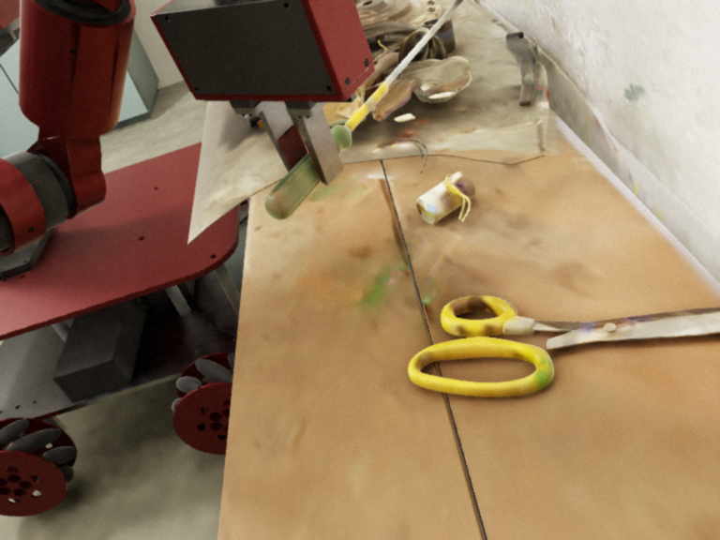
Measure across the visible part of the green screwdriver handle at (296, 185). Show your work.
Physical size ≈ 5.5 cm
Endpoints: (269, 214), (315, 167)
Size in pixels = √((315 - 269)² + (214 - 167)²) = 66 px
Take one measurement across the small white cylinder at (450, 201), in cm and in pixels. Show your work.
Physical size ≈ 5.5 cm
Endpoints: (425, 221), (473, 184)
Size in pixels = √((473 - 425)² + (221 - 184)²) = 61 px
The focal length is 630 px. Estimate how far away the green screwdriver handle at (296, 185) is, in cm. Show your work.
Depth = focal length × physical size / size in pixels = 630 × 5.5 / 66 = 52.5 cm
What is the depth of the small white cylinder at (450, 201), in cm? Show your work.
Depth = focal length × physical size / size in pixels = 630 × 5.5 / 61 = 56.8 cm
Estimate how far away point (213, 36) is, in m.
0.45
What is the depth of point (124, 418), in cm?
126.4
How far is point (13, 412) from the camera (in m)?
1.12
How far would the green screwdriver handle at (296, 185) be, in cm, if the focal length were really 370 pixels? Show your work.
Depth = focal length × physical size / size in pixels = 370 × 5.5 / 66 = 30.8 cm
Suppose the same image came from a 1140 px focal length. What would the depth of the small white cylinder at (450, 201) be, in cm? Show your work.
Depth = focal length × physical size / size in pixels = 1140 × 5.5 / 61 = 102.8 cm
